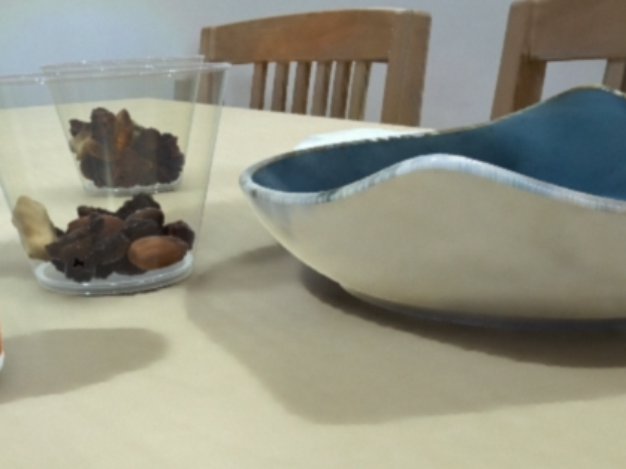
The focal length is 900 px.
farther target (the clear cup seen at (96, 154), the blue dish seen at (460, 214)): clear cup
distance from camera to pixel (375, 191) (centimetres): 20.9
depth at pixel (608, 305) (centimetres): 22.5
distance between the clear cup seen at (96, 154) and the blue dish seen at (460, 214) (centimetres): 11.3
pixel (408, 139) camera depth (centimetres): 37.3
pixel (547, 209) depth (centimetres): 19.9
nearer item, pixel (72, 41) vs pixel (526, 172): pixel (526, 172)
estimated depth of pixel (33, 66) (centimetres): 135.9
